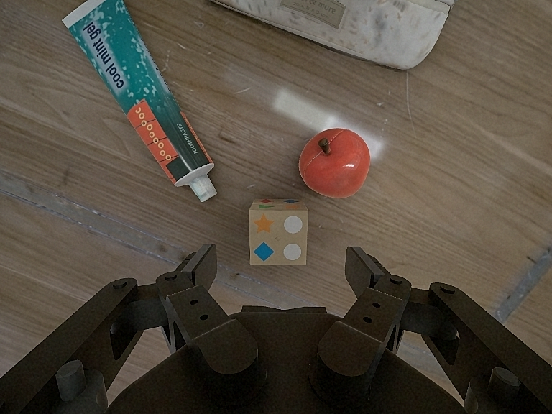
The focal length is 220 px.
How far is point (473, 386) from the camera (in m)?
0.061
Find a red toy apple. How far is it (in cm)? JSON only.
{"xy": [348, 159], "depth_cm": 16.3}
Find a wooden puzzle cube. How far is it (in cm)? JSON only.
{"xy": [274, 245], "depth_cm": 18.8}
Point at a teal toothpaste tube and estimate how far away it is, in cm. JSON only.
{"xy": [151, 114], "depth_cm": 17.6}
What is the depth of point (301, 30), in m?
0.188
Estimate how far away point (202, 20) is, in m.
0.194
